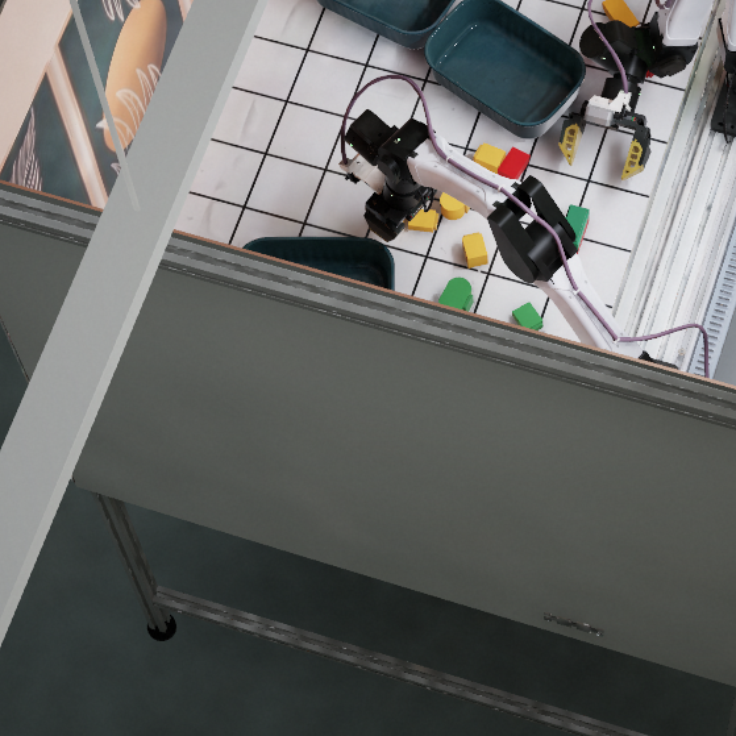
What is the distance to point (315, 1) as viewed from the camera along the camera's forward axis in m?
4.149

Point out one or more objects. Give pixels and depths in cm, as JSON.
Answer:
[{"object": "yellow-orange toy brick", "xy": [477, 256], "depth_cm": 390.0}, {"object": "teal container", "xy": [481, 71], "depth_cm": 406.7}]

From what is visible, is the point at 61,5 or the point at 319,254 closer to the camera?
the point at 61,5

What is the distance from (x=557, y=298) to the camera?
11.830 ft

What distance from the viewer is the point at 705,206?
394.9 centimetres

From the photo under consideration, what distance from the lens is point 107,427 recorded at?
3611 millimetres

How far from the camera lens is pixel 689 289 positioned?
12.766ft

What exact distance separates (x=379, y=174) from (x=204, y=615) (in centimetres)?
92.3

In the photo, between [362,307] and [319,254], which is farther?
[319,254]

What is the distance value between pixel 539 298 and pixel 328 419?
70.4cm

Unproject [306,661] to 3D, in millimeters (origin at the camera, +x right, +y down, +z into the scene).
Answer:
(-109, 517, 4498)

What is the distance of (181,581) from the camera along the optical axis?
4577mm

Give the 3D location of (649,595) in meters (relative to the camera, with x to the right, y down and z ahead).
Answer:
(0.384, 0.311, 3.483)

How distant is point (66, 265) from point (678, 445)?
2.546 feet

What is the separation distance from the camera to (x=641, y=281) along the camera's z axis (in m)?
3.933

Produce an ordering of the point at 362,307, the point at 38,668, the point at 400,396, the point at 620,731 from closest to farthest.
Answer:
the point at 362,307
the point at 400,396
the point at 620,731
the point at 38,668

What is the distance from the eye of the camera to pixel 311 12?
4.141m

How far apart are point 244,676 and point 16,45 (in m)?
1.656
